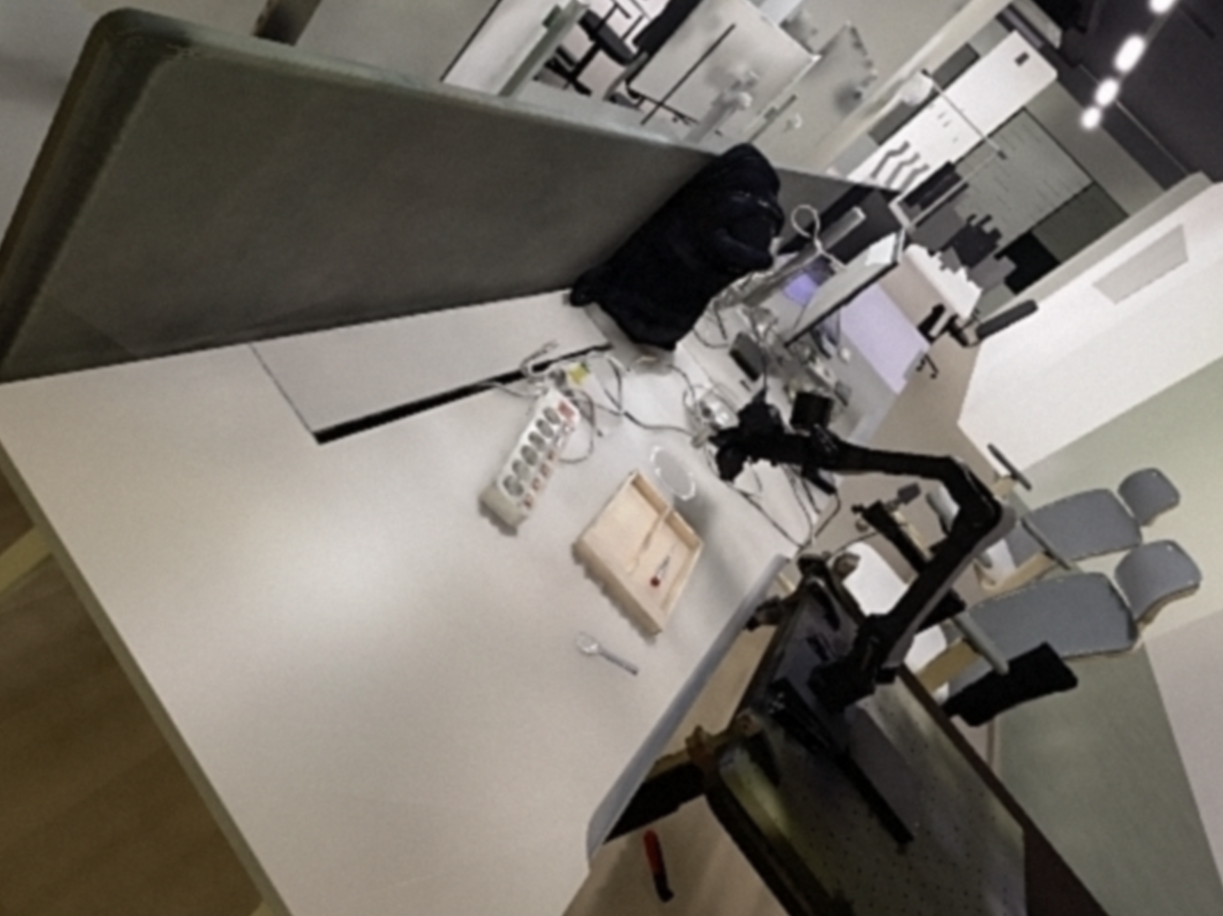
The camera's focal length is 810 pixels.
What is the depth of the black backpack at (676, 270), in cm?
169.1
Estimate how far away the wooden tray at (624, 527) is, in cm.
128.4
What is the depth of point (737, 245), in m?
1.65
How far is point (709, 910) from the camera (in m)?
1.98
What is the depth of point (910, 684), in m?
1.71
